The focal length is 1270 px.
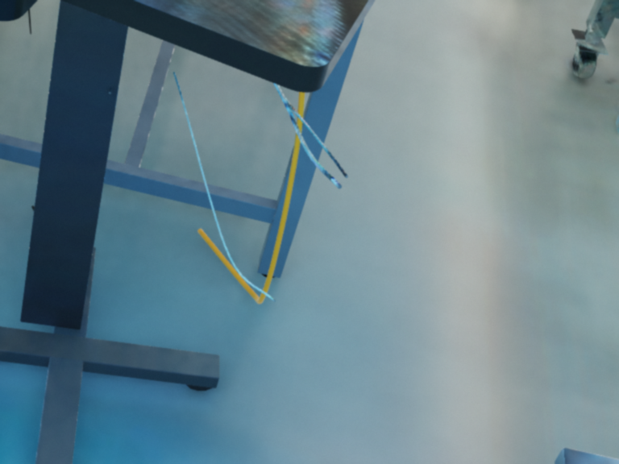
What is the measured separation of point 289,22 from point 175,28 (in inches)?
5.74

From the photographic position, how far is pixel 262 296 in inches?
96.91

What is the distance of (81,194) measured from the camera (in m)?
2.128

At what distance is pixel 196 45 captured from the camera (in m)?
1.532

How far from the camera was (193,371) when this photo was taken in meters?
2.339

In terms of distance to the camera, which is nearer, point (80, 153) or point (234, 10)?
point (234, 10)

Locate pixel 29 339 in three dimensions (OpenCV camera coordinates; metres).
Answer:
(-0.506, 0.194, 2.300)

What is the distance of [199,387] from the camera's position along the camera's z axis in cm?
237.8

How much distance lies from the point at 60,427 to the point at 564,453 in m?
1.051

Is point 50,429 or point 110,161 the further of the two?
point 110,161

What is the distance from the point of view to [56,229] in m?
2.177

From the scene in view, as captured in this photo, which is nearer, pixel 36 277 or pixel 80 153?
pixel 80 153

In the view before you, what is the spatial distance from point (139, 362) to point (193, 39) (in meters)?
0.939

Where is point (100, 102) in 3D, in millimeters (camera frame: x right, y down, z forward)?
(-330, -204, 2005)

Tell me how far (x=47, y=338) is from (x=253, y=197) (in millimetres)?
514

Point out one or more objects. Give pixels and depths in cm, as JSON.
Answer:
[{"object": "yellow-orange cord", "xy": [272, 266], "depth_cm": 238.4}, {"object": "dark table", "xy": [284, 28], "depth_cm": 156.0}]

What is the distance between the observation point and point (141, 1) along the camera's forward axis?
152.2cm

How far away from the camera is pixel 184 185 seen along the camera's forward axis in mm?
2541
